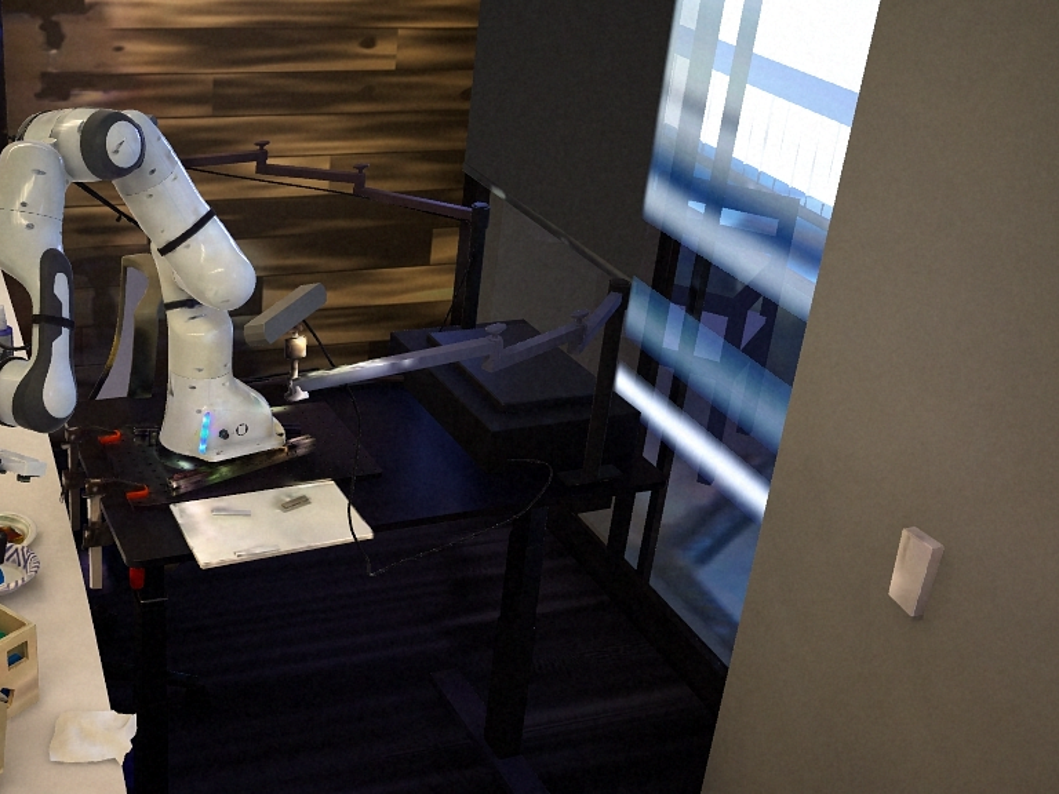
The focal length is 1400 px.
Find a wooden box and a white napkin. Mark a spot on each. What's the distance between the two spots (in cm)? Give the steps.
Wooden box: pixel (28, 687), depth ≈ 209.9 cm
White napkin: pixel (115, 729), depth ≈ 205.6 cm
Gap in the image plane ≈ 14.8 cm
Depth gap = 209.9 − 205.6 = 4.3 cm
Straight-line distance = √(gap in the image plane² + depth gap²) = √(14.8² + 4.3²) = 15.4 cm
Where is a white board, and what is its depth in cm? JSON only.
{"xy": [294, 507], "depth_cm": 238.9}
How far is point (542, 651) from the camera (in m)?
3.61
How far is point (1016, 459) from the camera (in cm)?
177.0
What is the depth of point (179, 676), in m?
3.25
